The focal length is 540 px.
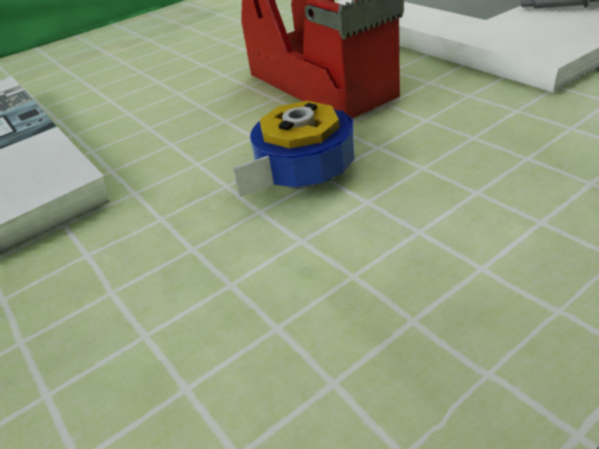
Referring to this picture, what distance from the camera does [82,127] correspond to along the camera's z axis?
437 mm

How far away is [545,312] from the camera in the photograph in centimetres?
23.4

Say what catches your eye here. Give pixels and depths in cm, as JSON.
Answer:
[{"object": "cap", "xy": [271, 128], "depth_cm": 32.0}, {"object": "hub", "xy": [303, 119], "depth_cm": 31.6}, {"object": "housing", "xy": [321, 67], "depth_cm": 38.2}, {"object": "roll", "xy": [324, 168], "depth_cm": 31.0}, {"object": "cutter", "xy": [345, 23], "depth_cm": 34.5}]

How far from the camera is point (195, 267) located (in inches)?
11.23

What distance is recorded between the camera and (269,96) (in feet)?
1.45

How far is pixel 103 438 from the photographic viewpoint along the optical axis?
212 mm

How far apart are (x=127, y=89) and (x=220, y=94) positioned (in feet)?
0.32

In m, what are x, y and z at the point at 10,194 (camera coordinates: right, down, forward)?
(-0.177, -0.019, 0.329)

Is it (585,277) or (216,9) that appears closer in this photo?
(585,277)

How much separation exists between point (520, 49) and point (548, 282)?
0.775 ft

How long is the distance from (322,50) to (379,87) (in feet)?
0.17

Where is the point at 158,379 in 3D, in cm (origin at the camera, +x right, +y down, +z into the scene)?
(-6.1, 6.7, 23.1)

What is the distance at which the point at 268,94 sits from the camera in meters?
0.45

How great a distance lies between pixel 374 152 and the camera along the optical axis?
1.159 ft

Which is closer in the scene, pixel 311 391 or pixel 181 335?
pixel 311 391

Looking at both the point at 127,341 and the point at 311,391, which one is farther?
the point at 127,341

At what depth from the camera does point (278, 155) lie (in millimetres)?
308

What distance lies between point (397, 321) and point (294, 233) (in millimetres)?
83
